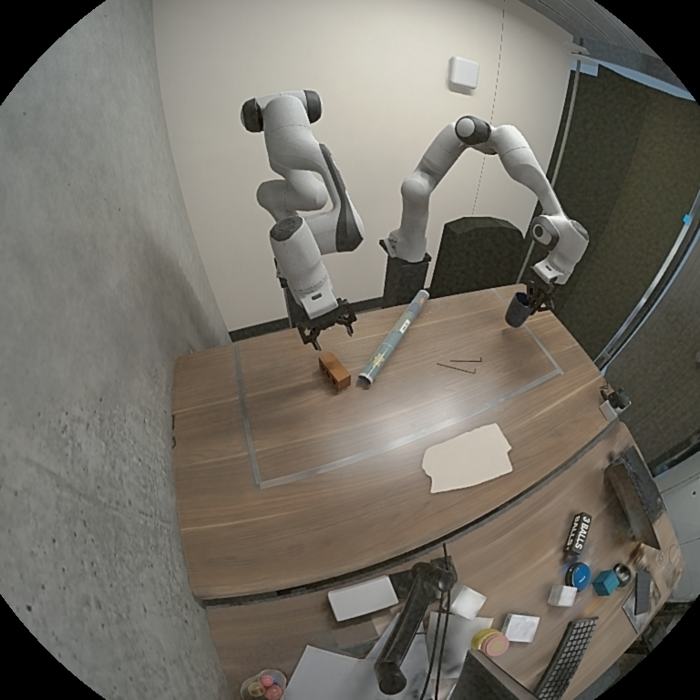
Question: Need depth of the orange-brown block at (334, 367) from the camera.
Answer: 79.9 centimetres

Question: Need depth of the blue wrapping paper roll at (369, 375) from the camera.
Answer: 80.4 centimetres

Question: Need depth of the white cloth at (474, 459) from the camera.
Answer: 67.6 centimetres

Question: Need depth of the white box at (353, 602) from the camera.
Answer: 46.4 centimetres

